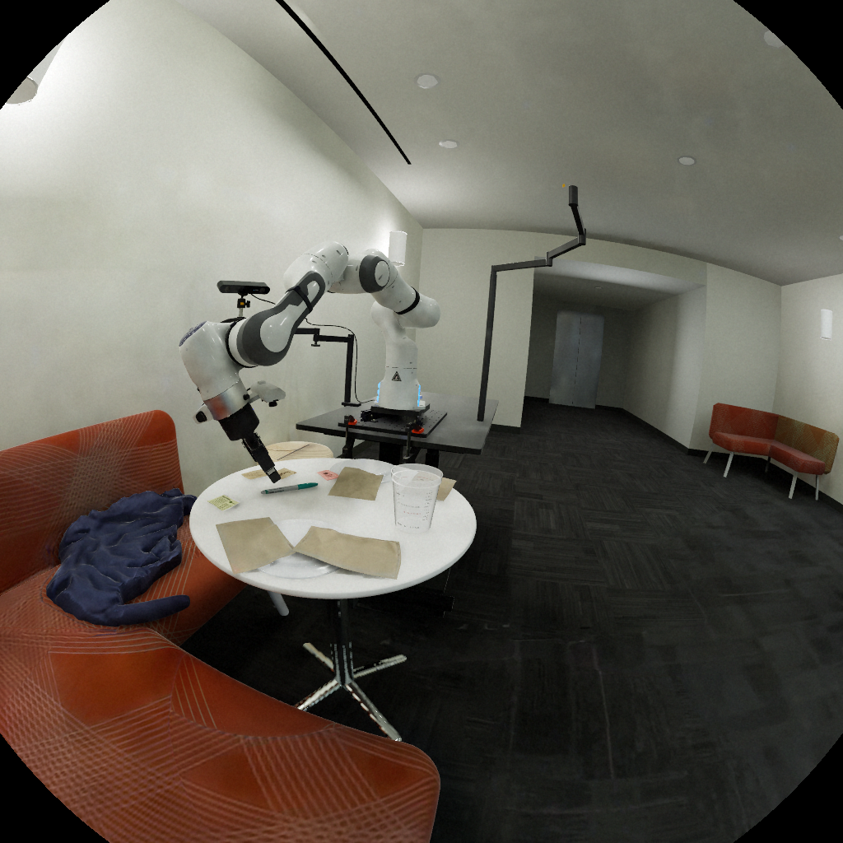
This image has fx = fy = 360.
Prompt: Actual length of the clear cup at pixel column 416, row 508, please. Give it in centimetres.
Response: 13.5 cm

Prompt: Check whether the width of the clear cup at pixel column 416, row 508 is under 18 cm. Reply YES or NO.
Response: YES

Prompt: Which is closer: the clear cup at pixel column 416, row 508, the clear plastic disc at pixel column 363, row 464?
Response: The clear cup

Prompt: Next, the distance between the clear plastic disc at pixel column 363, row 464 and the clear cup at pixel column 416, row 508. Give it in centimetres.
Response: 36.5 cm

